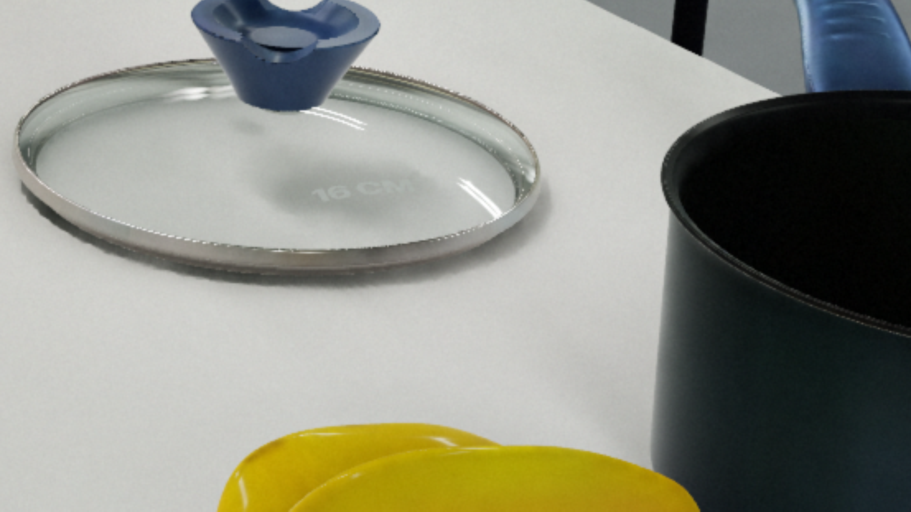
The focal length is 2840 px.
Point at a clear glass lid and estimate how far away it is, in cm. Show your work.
Position in the image: (323, 180)
Opposite edges: (26, 110), (536, 156)
Span in the image = sqrt((536 - 26)^2 + (156 - 110)^2) = 512 px
Real span ≈ 16.9 cm
Depth = focal length * real span / span in the image = 2840 * 16.9 / 512 = 93.7 cm
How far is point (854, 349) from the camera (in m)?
0.668
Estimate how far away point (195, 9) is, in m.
0.916
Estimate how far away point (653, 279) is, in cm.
88.6
